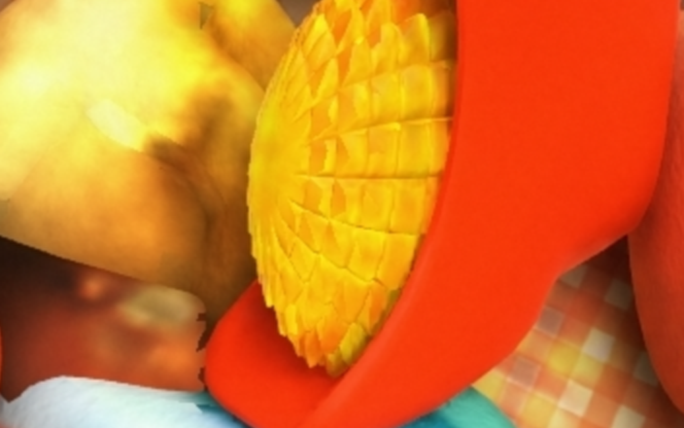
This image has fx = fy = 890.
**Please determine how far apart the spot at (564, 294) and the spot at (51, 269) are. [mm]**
91 mm

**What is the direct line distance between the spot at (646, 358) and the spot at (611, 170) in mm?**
49 mm

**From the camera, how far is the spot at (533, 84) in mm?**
107 mm

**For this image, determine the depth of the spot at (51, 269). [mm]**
120 mm

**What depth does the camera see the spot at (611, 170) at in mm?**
126 mm

